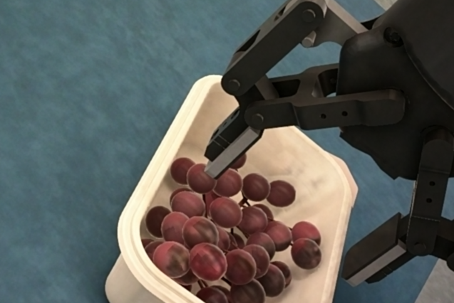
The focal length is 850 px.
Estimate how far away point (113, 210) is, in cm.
49.6
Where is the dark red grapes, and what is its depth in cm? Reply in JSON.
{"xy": [252, 281], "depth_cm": 43.1}
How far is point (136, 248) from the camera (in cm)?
40.9
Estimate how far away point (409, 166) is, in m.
0.358
